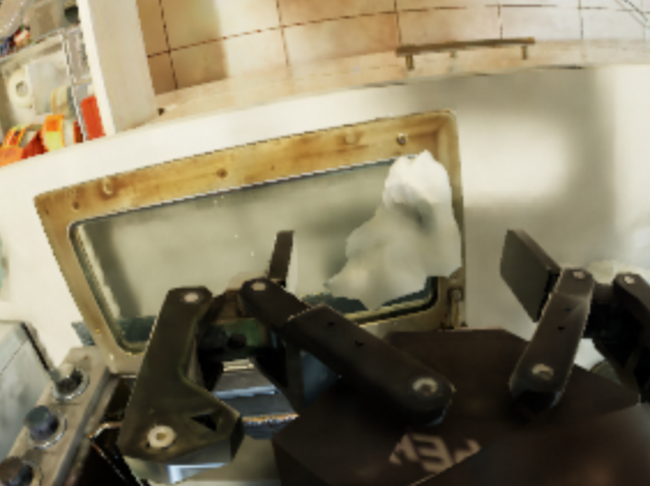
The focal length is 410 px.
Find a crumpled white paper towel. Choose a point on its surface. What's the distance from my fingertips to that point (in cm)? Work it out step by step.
Where the fingertips would meet: at (398, 238), depth ≈ 17.0 cm
Crumpled white paper towel: at (399, 249), depth ≈ 28.1 cm
Ahead = object depth - fingertip depth = 28.1 - 17.0 = 11.1 cm
Right of the fingertips ≈ 2.3 cm
Down from the fingertips ≈ 1.9 cm
Distance = √(ahead² + right² + down²) = √(11.1² + 2.3² + 1.9²) = 11.5 cm
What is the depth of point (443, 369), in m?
0.08
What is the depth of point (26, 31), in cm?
44.9
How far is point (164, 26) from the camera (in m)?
1.13
